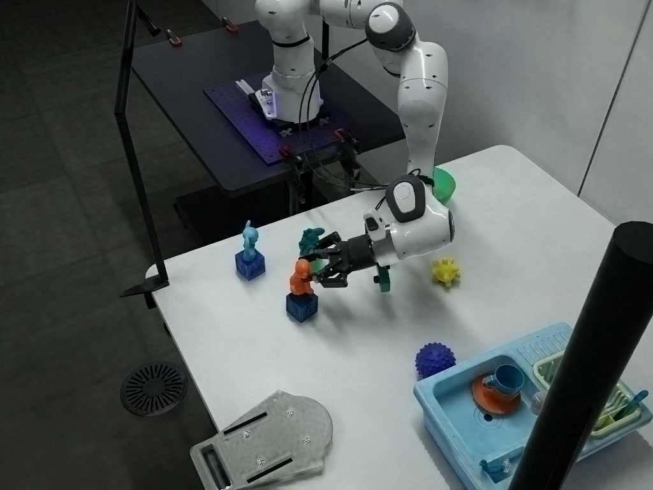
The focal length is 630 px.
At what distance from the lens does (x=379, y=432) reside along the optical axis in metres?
1.279

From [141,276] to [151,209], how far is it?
0.405 meters

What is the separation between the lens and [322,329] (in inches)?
57.80

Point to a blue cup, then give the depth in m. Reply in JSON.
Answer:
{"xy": [504, 382], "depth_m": 1.287}

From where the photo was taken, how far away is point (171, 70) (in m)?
2.113

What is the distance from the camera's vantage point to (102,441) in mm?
1962

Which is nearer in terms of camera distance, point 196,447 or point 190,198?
point 196,447

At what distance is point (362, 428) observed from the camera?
128.5 cm

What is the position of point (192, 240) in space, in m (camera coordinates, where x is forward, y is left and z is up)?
(2.627, 0.559, 0.020)

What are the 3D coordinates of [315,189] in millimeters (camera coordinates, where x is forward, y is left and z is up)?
(2574, 43, 228)

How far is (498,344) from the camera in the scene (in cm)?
144.7

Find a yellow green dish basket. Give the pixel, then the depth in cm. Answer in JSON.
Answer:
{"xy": [606, 426], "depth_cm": 118.1}

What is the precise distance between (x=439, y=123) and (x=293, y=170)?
0.463 meters

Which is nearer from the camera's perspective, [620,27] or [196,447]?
[196,447]

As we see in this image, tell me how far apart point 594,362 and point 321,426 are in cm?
105.5

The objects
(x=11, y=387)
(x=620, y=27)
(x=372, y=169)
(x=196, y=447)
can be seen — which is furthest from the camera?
(x=372, y=169)

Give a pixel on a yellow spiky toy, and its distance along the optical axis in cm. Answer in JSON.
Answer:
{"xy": [447, 272], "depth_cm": 154.4}

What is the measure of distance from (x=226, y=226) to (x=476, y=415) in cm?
138.1

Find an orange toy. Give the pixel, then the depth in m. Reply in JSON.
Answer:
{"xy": [296, 288], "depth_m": 1.436}

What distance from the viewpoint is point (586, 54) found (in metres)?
1.650

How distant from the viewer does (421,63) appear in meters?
1.401
